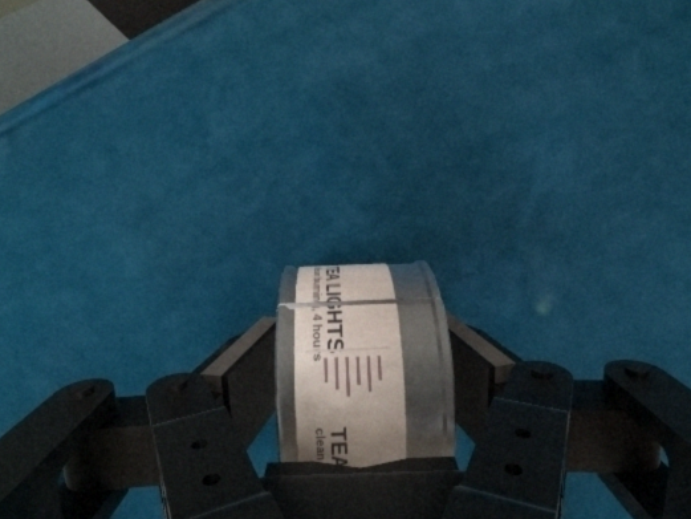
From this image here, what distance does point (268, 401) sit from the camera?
5.41 inches

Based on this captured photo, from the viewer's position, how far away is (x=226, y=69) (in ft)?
0.587

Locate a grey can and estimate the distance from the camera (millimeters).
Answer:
[312,284], 124 millimeters

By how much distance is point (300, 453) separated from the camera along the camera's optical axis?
11.0 centimetres

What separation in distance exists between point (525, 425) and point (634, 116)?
0.470 ft

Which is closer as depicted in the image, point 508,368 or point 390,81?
point 508,368

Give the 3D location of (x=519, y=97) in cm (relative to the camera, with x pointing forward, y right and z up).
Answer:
(18.0, 6.0, 5.6)

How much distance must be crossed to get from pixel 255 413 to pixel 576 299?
118 mm

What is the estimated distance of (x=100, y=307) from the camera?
18.1cm

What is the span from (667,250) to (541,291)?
4.6cm

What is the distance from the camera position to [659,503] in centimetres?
10.0

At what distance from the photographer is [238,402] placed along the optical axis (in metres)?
0.121

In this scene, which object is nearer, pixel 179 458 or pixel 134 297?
pixel 179 458

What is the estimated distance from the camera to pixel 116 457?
107 mm

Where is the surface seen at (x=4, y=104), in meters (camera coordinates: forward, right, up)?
(0.865, -0.566, 0.258)

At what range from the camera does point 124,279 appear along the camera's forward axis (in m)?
0.181

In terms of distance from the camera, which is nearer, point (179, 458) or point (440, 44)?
point (179, 458)
